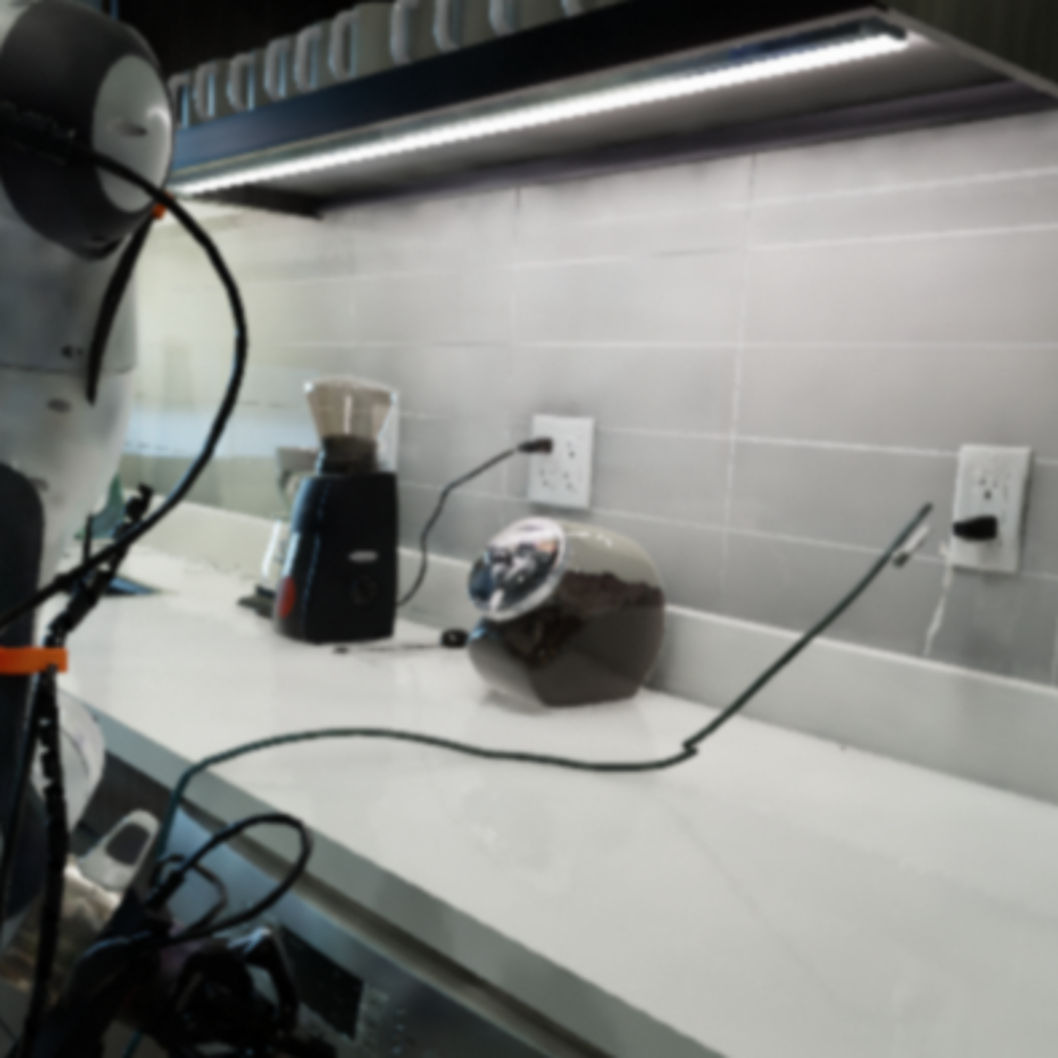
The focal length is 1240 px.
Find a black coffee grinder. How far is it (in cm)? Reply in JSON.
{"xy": [349, 577], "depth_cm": 165.7}
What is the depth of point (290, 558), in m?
1.667
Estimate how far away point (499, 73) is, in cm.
113.3
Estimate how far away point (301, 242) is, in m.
2.065
